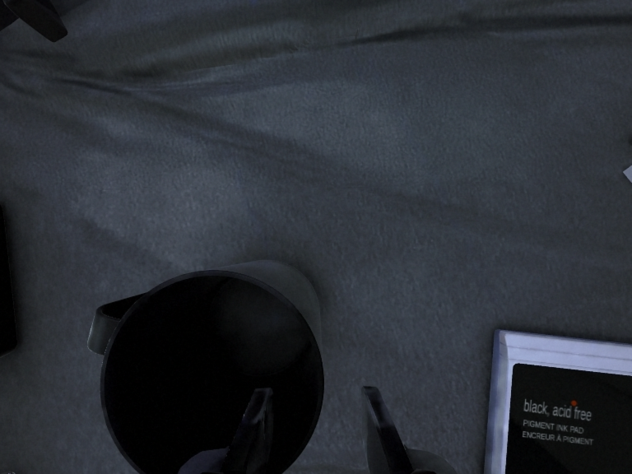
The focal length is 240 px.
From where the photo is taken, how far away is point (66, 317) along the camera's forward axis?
194 millimetres

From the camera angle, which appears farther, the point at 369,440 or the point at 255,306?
the point at 255,306

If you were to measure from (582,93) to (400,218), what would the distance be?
17.7 cm

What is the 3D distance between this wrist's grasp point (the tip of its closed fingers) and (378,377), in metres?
0.111

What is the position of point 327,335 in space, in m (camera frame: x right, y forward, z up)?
(0.009, 0.190, -0.077)

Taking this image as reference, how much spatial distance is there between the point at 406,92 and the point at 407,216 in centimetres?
10.1

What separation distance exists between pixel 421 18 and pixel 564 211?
0.190 meters

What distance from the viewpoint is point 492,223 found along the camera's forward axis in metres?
0.192

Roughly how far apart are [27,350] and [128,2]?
0.931ft

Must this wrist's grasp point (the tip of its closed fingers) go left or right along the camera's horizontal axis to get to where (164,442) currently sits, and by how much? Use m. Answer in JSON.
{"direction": "left", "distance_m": 0.062}

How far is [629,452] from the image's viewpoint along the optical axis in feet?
0.553

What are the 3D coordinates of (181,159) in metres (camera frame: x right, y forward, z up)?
(-0.109, 0.197, 0.063)

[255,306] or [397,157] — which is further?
[397,157]

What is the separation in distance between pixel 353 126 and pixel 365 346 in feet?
0.572

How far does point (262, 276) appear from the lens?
0.326 feet

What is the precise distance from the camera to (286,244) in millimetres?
195

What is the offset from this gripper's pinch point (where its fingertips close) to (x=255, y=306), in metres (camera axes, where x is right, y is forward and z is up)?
(-0.040, 0.060, 0.025)

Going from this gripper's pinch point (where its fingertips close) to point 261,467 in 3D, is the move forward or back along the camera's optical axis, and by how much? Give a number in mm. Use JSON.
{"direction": "back", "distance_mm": 20}

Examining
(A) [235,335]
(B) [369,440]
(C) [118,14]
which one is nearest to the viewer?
(B) [369,440]

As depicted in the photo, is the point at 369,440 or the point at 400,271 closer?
the point at 369,440

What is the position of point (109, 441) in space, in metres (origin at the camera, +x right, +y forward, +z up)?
(-0.161, 0.189, -0.159)

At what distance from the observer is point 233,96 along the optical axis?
19.3 cm

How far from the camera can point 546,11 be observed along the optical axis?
19.8cm

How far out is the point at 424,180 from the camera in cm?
19.5

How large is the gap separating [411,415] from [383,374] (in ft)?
0.126

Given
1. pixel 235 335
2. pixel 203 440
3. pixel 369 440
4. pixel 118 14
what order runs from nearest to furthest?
pixel 369 440 → pixel 203 440 → pixel 235 335 → pixel 118 14

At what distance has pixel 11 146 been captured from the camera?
0.199 metres
